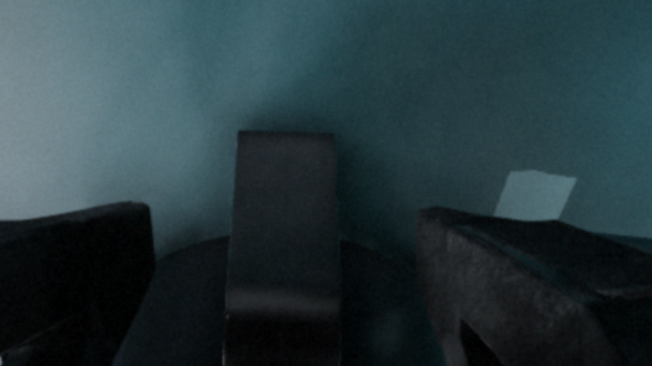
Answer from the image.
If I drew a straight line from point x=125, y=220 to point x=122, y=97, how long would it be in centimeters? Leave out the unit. 2.8
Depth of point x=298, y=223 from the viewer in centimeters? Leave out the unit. 12.3
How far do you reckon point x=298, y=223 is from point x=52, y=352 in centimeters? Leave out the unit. 3.9
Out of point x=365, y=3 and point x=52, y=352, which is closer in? point x=52, y=352
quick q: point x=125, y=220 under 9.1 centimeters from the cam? No
